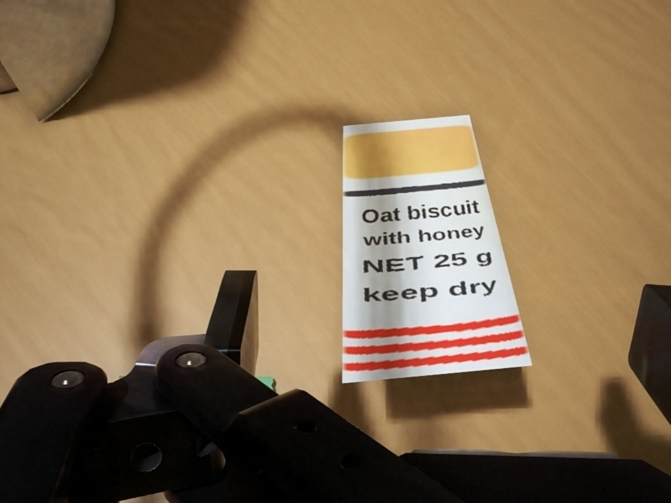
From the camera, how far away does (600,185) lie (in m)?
0.289

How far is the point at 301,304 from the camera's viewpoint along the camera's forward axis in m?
0.268

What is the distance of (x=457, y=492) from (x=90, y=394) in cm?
5.5

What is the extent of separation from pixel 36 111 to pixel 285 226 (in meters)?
0.114

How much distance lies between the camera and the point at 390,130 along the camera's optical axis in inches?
9.93

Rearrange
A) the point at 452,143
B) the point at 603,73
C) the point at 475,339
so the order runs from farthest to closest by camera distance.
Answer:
the point at 603,73 > the point at 452,143 > the point at 475,339

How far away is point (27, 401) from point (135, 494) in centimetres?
2.4

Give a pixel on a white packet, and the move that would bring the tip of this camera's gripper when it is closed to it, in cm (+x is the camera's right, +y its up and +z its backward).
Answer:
(421, 225), offset (0.1, 1.8, -4.5)

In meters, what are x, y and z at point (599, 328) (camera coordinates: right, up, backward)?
(0.102, -0.030, -0.267)

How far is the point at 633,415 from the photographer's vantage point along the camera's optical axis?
0.256m

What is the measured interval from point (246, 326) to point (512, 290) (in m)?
0.100

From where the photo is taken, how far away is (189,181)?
284 mm

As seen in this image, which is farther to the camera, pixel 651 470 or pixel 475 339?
pixel 475 339

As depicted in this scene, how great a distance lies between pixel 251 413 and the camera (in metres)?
0.093

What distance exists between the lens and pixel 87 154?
28.7 cm

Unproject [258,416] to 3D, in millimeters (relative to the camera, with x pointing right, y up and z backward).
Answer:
(-10, -22, -93)

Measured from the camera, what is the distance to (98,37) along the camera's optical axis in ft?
0.971

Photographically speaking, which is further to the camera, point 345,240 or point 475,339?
point 345,240
